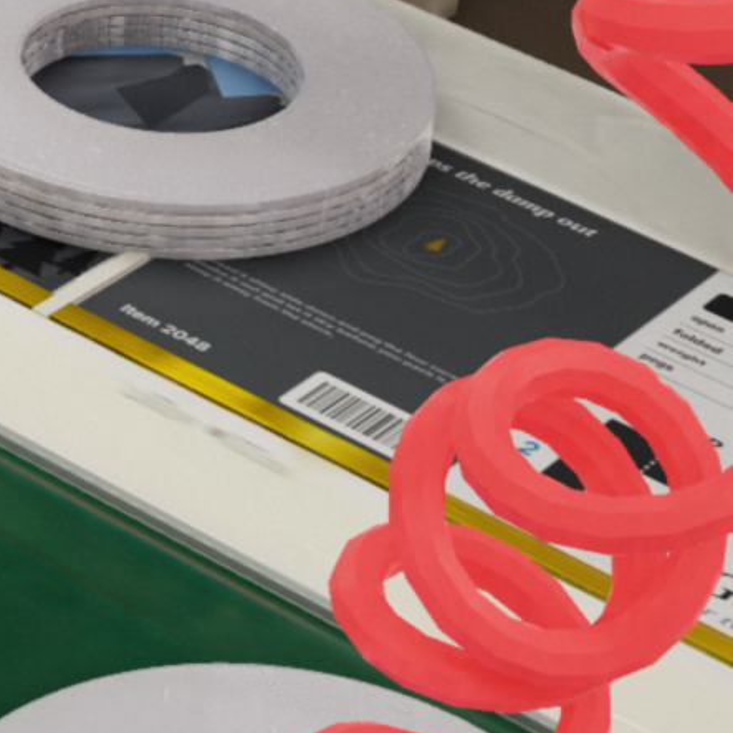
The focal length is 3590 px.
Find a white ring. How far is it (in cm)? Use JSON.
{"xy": [340, 103], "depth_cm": 128.7}
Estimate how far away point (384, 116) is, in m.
1.28
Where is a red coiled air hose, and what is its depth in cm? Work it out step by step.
Pixel: (498, 394)
Edges: (435, 698), (652, 370)
Span in pixels = sqrt((652 - 435)**2 + (698 - 370)**2) = 393 px
Physical span ~ 5.3 cm
Distance from the camera = focal length * physical span / span in pixels = 3590 * 5.3 / 393 = 48.4 cm
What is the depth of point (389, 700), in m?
1.03
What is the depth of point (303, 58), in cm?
131.3
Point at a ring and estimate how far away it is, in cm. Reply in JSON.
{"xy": [366, 210], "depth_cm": 125.4}
